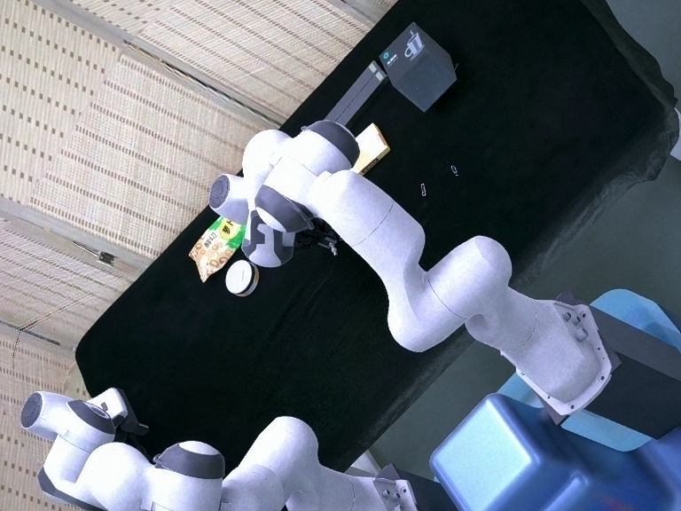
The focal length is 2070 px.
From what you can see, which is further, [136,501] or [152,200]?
[152,200]

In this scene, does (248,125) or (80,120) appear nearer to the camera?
(80,120)

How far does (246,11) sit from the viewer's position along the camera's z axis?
15.157 ft

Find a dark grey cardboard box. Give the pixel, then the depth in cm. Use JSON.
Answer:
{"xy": [416, 65], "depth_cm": 418.5}

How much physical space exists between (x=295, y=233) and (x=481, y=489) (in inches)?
25.98

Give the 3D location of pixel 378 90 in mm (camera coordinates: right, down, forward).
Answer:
(80, -349, 4367)

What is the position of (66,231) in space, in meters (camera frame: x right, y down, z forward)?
(-0.600, -0.051, 4.524)

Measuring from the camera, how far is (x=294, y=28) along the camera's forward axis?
15.388ft

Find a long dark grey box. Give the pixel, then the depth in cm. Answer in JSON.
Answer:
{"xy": [365, 90], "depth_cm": 437.8}

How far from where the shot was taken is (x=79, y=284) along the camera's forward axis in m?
4.794

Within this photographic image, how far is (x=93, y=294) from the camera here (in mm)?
4861

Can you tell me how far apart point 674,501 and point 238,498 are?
1010 millimetres

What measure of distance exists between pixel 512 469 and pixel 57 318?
1549 mm

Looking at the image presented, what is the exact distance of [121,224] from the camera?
466.3cm

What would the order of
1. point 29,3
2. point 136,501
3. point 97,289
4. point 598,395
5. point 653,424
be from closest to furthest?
point 136,501
point 598,395
point 653,424
point 29,3
point 97,289

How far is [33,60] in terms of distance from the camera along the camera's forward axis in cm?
451.8

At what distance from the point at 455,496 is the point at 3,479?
1468 millimetres

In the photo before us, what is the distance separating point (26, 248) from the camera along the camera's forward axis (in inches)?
180.56

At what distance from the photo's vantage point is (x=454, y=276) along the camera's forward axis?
141.39 inches
